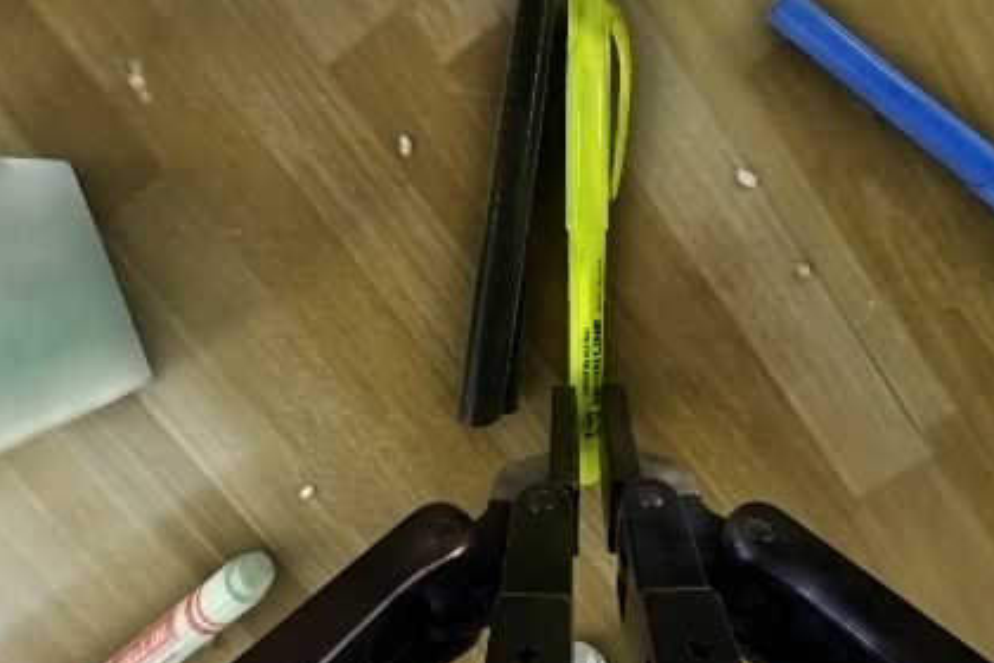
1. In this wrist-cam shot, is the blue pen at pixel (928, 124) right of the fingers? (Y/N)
Y.
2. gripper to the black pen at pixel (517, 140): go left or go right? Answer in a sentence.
To center on the black pen at pixel (517, 140), the arm must translate left.
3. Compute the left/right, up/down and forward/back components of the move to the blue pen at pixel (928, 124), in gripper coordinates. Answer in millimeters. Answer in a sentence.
The fingertips will meet the blue pen at pixel (928, 124) after a gripper-frame move of 89 mm right, 80 mm up and 15 mm forward.
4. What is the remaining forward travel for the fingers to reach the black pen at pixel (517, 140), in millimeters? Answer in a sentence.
Ignoring sideways offset, the black pen at pixel (517, 140) is ahead of the fingertips along the approach axis by 13 mm.
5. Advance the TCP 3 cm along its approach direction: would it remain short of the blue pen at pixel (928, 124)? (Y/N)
N.
